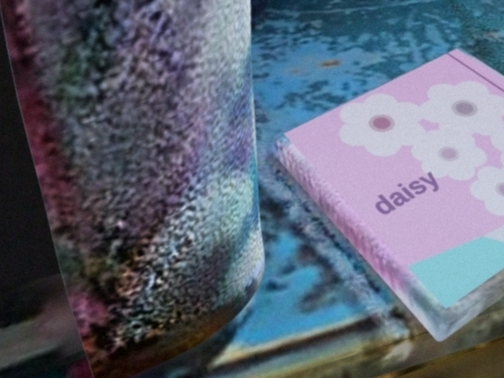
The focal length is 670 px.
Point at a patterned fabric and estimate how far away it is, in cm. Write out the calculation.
Pixel: (163, 159)
Edge pixels: (15, 89), (250, 29)
Size in pixels = √((250 − 15)² + (89 − 29)²) = 243 px
Actual size ≈ 4.9 cm
Depth = focal length × actual size / size in pixels = 670 × 4.9 / 243 = 13.5 cm
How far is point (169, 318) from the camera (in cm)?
18.4
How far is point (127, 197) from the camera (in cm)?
15.2
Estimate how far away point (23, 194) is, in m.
0.21
